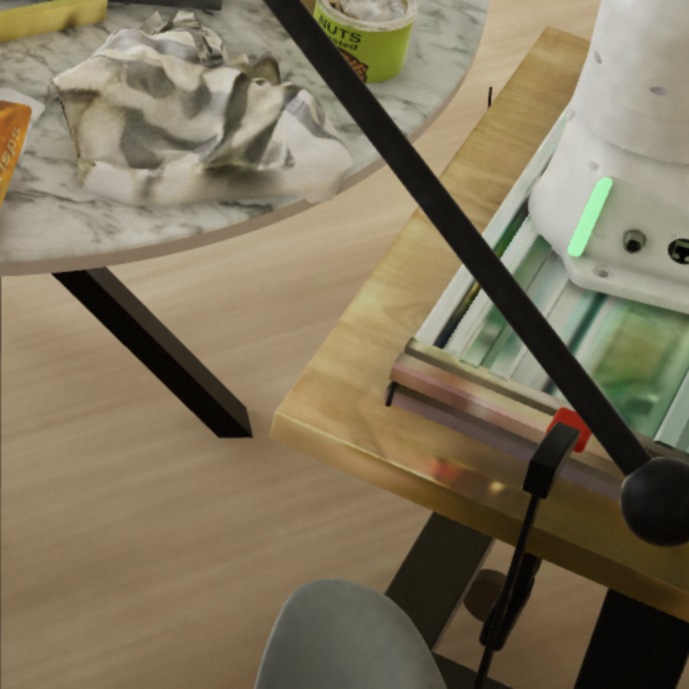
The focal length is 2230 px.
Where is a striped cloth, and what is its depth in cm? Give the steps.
Pixel: (190, 143)
Edges: (63, 110), (319, 105)
Size in the image = sqrt((319 - 63)^2 + (110 - 105)^2) = 256 px
True size: about 19.9 cm
Distance from the camera = focal length * true size / size in the image = 2230 * 19.9 / 256 = 173.3 cm
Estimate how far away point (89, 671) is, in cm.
230.1
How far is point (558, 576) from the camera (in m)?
2.47
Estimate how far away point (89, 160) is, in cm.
171.2
